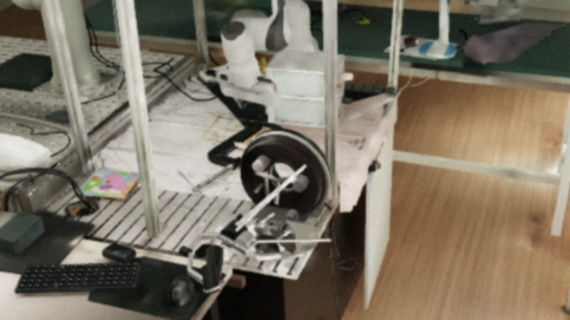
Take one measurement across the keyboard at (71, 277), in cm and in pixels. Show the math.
Physical size ~ 28.0 cm
Edge pixels: (19, 279), (137, 275)
Apparent size = sqrt((137 - 19)**2 + (279 - 275)**2) = 118 px
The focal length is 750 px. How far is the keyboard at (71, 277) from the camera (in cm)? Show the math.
Depth = focal length * physical size / apparent size = 750 * 28.0 / 118 = 178.0 cm
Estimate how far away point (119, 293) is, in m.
1.78
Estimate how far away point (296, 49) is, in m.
2.77
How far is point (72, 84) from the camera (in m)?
2.12
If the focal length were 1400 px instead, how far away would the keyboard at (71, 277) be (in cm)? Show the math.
Depth = focal length * physical size / apparent size = 1400 * 28.0 / 118 = 332.2 cm
